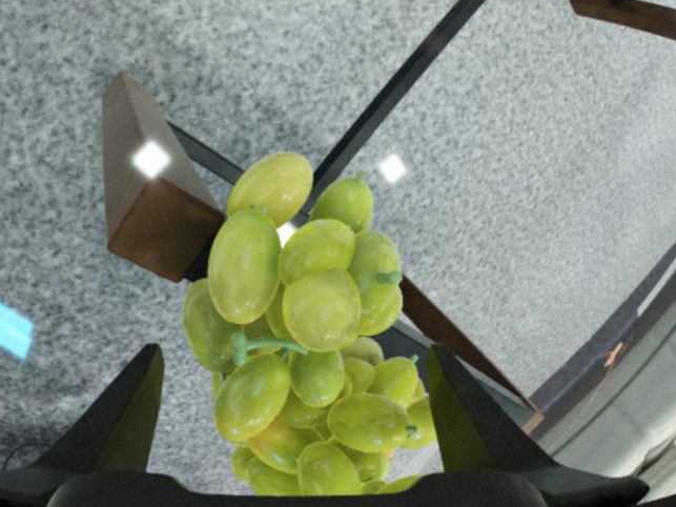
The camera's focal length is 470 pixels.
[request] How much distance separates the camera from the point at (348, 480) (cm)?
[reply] 14.2
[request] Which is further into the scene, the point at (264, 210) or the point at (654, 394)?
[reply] point at (654, 394)
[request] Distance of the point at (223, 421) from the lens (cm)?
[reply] 13.0
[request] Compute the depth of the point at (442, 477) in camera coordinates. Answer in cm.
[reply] 3.3
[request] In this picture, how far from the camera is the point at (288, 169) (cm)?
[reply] 14.1
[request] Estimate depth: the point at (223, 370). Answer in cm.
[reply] 14.8
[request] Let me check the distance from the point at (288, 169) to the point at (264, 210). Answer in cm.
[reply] 1.5
